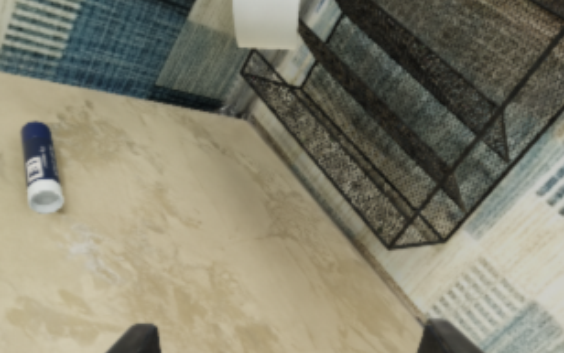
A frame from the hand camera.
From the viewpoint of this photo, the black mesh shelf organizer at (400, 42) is 54.2 centimetres away.
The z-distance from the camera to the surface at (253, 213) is 56.5 centimetres.
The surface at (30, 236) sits 36.7 centimetres from the camera.
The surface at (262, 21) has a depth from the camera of 18.5 centimetres.
